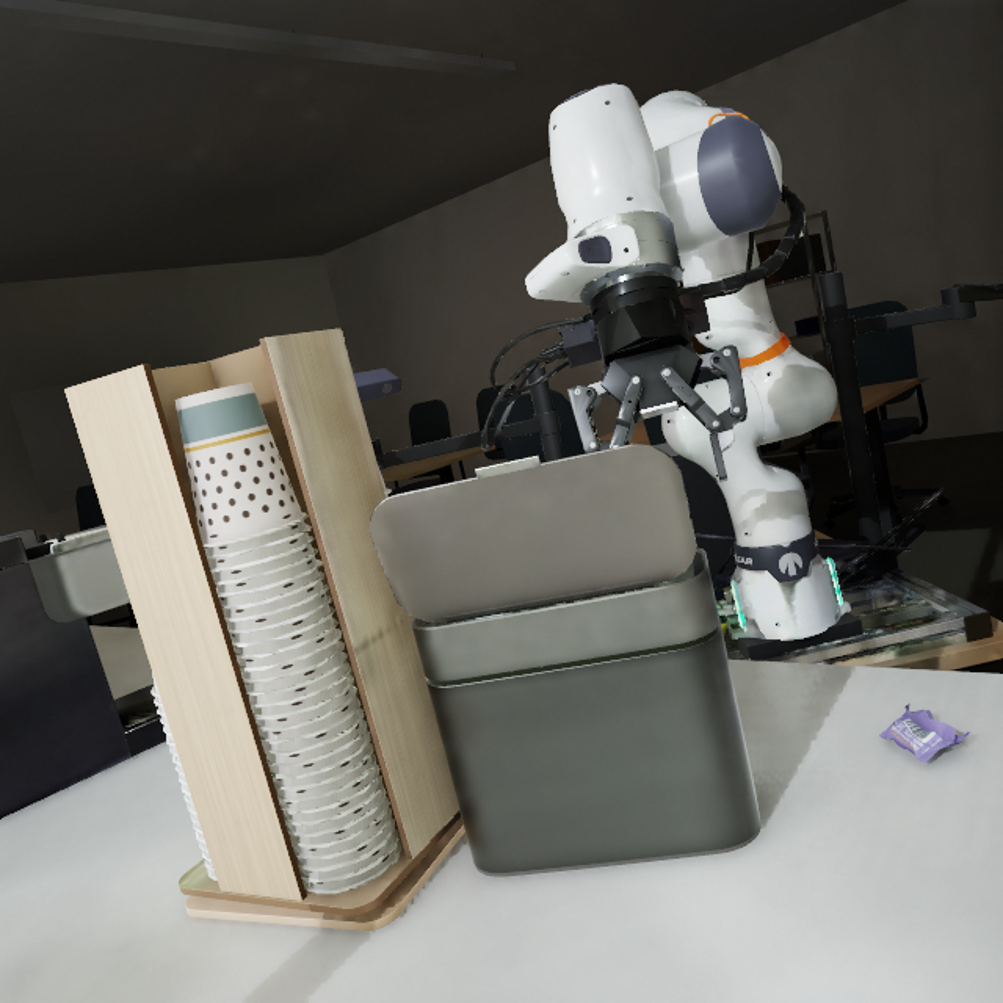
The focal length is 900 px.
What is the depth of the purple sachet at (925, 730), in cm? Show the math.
Actual span ≈ 3.5 cm
Edge pixels: (913, 753), (933, 718)
Span in pixels = √((933 − 913)² + (753 − 718)²) = 40 px
Depth = focal length × actual span / span in pixels = 900 × 3.5 / 40 = 78.8 cm
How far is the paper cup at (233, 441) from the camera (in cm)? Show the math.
Actual span ≈ 11.5 cm
Edge pixels: (220, 388), (257, 537)
Span in pixels = √((257 − 220)² + (537 − 388)²) = 154 px
Depth = focal length × actual span / span in pixels = 900 × 11.5 / 154 = 67.2 cm
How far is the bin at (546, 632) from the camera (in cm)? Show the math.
Actual span ≈ 23.5 cm
Edge pixels: (429, 697), (722, 634)
Span in pixels = √((722 − 429)² + (697 − 634)²) = 300 px
Depth = focal length × actual span / span in pixels = 900 × 23.5 / 300 = 70.5 cm
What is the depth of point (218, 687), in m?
0.70
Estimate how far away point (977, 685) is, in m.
0.86
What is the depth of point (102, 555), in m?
1.22
